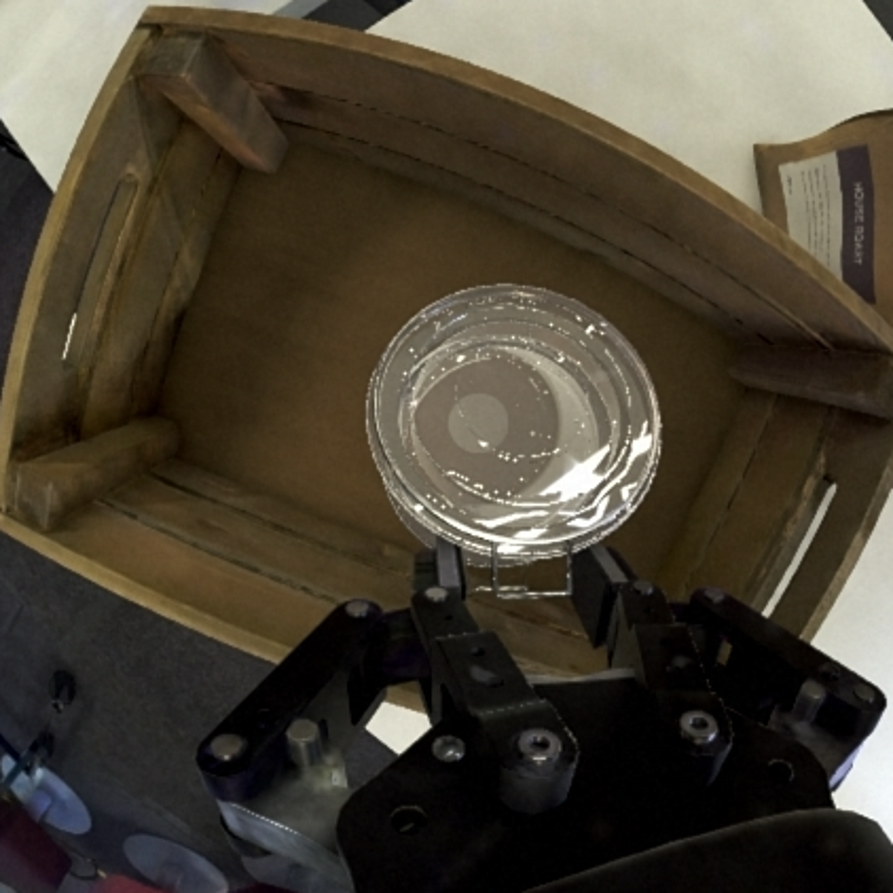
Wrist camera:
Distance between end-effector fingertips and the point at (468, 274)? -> 17.2 centimeters
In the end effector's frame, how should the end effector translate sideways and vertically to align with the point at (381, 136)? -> left 4.8 centimeters, up 16.5 centimeters
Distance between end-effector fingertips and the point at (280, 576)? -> 11.1 centimeters
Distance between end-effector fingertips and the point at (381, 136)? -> 19.5 centimeters
